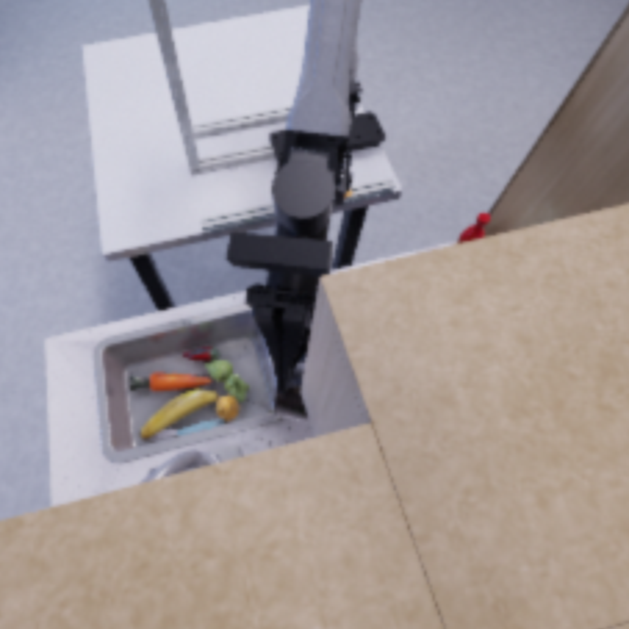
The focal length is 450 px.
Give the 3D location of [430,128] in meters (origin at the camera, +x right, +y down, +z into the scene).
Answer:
(0.392, -0.693, 1.719)

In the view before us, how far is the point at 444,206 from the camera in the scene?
5.145 ft

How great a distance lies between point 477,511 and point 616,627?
0.053m

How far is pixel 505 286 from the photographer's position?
0.730ft

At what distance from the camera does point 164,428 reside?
641 millimetres

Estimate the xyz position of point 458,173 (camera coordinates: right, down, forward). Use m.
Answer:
(0.465, -0.498, 1.636)

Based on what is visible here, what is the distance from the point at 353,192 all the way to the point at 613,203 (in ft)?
1.198

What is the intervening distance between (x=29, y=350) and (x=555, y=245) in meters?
1.391

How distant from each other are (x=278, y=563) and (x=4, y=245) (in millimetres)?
1614

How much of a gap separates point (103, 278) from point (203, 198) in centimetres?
76.5

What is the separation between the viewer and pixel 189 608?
0.155 meters

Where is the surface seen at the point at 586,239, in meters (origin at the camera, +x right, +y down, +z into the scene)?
(0.126, -0.037, 0.238)

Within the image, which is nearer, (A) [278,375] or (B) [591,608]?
(B) [591,608]

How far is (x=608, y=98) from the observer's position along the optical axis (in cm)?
47.9

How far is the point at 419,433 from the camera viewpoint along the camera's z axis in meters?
0.189

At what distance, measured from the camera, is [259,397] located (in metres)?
0.689

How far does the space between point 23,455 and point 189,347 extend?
769 millimetres

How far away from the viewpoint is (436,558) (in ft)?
0.560

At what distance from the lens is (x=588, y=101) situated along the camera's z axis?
49.9 cm
